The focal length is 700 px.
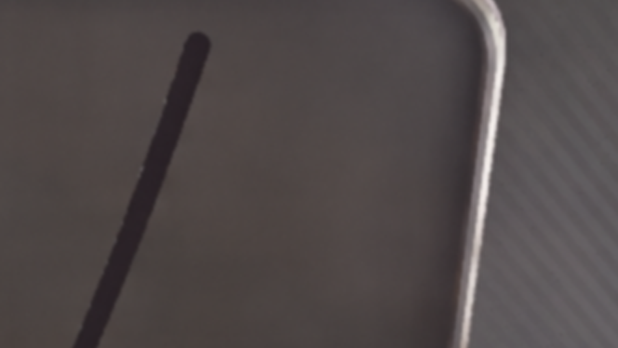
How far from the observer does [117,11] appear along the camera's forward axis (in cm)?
6.7

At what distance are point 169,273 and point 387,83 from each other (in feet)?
0.10

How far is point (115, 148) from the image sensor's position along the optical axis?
0.07 metres

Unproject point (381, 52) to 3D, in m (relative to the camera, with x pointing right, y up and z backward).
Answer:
(0.007, 0.012, -0.071)

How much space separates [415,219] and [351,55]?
0.02 m

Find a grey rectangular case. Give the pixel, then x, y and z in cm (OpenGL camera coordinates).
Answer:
(223,141), at (-0.9, 0.3, -7.2)

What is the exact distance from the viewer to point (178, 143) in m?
0.07

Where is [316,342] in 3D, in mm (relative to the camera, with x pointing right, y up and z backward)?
(1, -19, -80)

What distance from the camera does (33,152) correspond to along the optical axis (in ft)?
0.23

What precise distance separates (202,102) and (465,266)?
1.26 inches

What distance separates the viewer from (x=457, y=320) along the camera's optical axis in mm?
77

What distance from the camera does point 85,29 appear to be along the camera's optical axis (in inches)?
2.63

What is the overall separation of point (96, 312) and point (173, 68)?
31mm

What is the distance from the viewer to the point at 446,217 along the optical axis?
0.251 feet

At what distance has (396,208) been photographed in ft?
0.25
